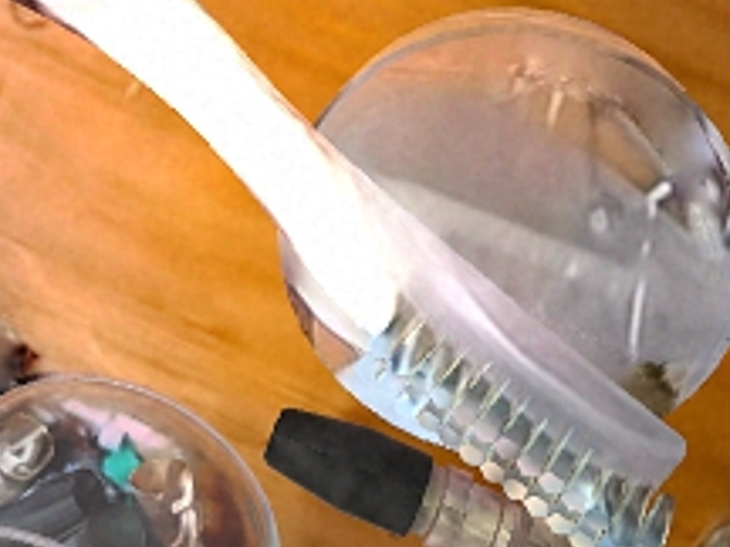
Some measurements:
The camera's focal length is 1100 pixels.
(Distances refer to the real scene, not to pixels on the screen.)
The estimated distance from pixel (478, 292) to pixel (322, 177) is 2.8 cm.
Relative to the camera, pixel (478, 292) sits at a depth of 16.2 cm.
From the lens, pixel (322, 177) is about 16.5 cm away.
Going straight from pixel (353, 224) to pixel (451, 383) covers 2.7 cm.
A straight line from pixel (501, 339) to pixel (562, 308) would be 3.1 cm long.
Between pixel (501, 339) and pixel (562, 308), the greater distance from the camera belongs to pixel (562, 308).
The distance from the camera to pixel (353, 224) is 16.6 cm.
